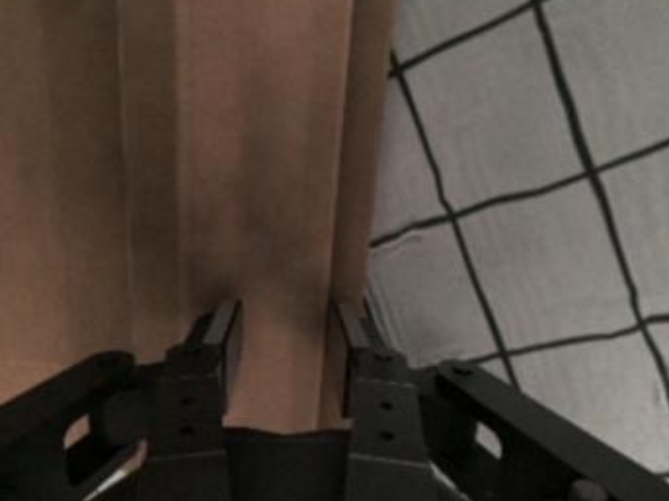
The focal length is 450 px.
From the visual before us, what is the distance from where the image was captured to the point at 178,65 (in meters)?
0.13

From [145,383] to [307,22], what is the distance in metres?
0.11

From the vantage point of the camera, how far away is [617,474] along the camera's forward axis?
79mm

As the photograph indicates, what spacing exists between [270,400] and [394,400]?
0.09 m

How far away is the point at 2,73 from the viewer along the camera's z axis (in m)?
0.18

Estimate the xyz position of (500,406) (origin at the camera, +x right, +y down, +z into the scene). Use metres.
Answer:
(0.034, 0.033, 0.096)

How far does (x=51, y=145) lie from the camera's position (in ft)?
0.62

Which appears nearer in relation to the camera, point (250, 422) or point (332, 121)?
point (332, 121)

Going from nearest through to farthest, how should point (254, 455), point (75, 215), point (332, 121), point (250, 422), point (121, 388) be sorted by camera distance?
point (254, 455)
point (121, 388)
point (332, 121)
point (250, 422)
point (75, 215)

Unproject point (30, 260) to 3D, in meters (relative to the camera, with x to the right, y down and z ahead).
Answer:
(-0.146, 0.004, 0.202)

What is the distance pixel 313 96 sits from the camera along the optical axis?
0.14 meters

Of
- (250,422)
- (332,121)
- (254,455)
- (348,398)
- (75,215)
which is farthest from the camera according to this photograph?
(75,215)

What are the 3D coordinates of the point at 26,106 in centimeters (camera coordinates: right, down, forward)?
(-13.4, -6.3, 18.5)

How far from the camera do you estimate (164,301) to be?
0.15 metres

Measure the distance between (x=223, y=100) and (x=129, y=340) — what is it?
12.2cm

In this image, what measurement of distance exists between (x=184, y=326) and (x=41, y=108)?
0.12 meters

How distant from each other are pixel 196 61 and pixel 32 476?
11.3 cm

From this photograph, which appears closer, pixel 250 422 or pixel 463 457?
pixel 463 457

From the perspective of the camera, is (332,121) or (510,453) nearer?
(510,453)

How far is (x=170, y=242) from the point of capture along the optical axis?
14.3 cm

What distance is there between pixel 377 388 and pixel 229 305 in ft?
0.23

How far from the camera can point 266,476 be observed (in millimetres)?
71

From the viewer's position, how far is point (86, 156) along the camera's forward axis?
18.3cm
